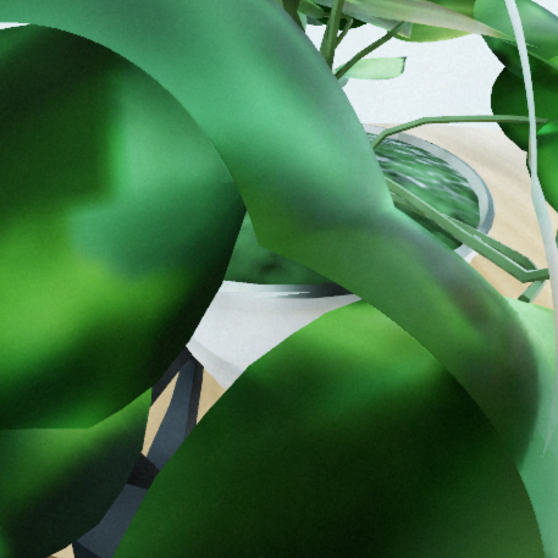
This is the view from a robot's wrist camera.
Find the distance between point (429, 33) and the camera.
3.2 inches
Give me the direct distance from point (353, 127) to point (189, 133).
0.9 inches
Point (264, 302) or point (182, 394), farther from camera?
Point (182, 394)
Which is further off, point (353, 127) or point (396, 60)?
Point (396, 60)
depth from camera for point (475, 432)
0.6 inches
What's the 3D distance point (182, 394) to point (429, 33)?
6.8 inches
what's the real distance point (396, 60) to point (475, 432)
6.3 inches
